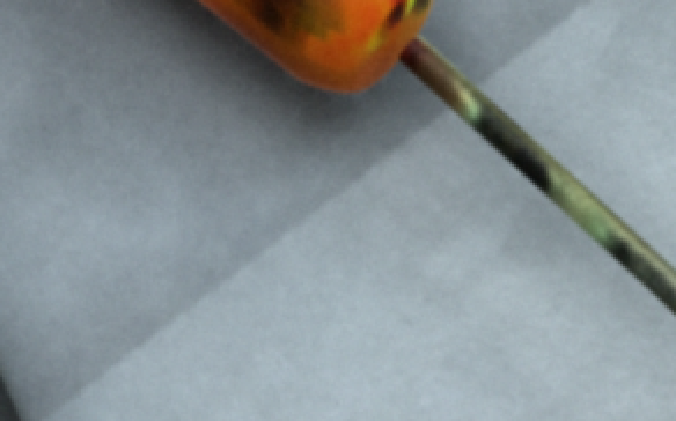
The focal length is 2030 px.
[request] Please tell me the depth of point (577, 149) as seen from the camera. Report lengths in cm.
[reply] Approximately 39.4 cm
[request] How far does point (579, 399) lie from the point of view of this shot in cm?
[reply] Approximately 37.9 cm
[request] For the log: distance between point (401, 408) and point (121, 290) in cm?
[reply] Approximately 5.7 cm
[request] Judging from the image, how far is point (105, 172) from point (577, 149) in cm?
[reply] Approximately 9.1 cm
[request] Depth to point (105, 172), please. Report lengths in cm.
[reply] Approximately 39.0 cm
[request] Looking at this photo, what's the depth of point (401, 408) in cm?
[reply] Approximately 37.8 cm
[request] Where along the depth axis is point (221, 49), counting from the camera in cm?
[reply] Approximately 39.9 cm
